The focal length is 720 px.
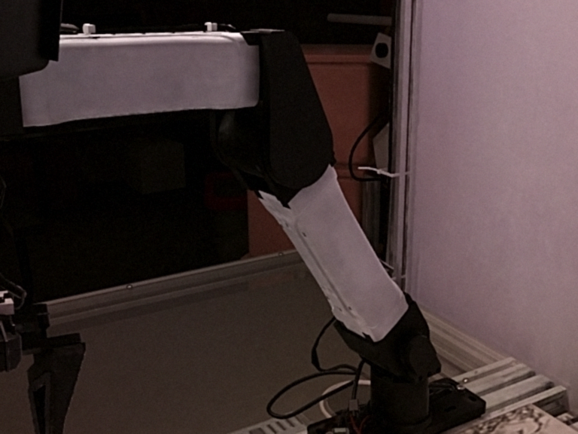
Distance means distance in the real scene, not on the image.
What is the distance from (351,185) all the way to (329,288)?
1.06m

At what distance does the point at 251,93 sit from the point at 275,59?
3.2 cm

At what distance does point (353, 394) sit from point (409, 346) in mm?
79

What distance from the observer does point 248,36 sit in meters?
0.53

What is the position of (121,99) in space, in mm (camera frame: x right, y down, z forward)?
(-114, -80, 490)

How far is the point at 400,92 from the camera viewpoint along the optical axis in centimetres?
99.3

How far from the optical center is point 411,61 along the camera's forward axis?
992 mm

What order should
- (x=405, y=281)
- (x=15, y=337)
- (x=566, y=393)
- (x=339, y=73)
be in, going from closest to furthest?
(x=15, y=337)
(x=566, y=393)
(x=405, y=281)
(x=339, y=73)

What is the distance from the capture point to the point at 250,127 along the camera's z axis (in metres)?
0.57

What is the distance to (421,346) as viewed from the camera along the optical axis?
2.325 ft

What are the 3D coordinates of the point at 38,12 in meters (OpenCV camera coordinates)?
(-0.084, -0.068, 0.239)

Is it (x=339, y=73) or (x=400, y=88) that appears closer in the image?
(x=400, y=88)

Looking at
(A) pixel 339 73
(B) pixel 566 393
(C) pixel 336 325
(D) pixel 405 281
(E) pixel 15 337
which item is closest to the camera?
(E) pixel 15 337

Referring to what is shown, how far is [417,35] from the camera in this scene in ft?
3.20

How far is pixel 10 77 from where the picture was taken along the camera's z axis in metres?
0.23

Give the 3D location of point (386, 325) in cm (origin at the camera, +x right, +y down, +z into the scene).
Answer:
(9.4, 10.5, 69.4)

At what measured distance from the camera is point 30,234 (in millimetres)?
1656

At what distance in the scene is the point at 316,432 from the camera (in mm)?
767

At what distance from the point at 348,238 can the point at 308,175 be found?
3.79 inches

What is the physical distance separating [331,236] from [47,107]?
276 millimetres

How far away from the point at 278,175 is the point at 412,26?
0.51m

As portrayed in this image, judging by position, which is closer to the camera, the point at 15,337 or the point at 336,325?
the point at 15,337

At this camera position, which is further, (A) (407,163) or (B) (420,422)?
(A) (407,163)
